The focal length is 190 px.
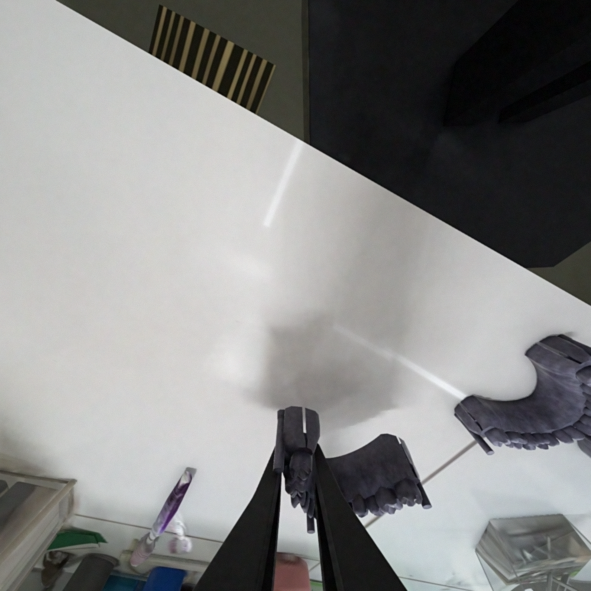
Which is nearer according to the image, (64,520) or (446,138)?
(64,520)

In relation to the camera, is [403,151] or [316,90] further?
[403,151]

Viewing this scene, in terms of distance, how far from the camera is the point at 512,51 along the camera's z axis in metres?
0.217

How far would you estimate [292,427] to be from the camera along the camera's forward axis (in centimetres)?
9.1

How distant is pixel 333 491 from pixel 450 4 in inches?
22.74

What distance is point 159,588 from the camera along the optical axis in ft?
0.798

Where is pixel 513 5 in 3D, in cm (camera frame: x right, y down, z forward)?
(25.2, -33.5, 21.5)

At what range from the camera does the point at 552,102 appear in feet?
0.871

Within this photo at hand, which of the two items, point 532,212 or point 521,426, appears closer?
point 521,426

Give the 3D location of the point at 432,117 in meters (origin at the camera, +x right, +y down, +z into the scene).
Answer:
(0.235, -0.305, 0.318)

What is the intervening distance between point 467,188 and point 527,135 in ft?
0.368

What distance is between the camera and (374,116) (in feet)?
1.042

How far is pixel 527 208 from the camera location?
0.372 m

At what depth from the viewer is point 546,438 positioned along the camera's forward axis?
0.117 metres

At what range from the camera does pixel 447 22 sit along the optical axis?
0.909 feet

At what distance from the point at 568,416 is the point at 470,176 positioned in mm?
413

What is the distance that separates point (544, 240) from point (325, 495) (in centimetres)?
64.0
